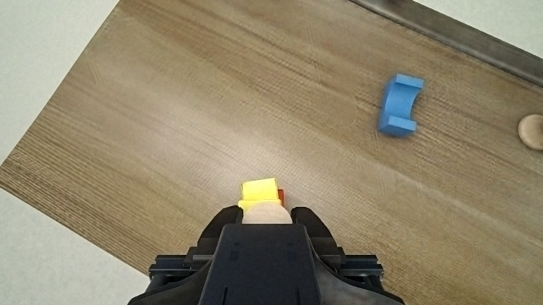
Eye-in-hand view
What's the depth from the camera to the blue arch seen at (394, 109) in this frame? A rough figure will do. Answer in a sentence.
I'd say 0.31 m.

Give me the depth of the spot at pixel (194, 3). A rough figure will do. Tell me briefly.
Approximately 0.35 m.

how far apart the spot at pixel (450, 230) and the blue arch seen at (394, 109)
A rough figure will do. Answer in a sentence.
My estimate is 0.15 m.

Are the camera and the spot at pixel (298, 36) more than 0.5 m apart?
No

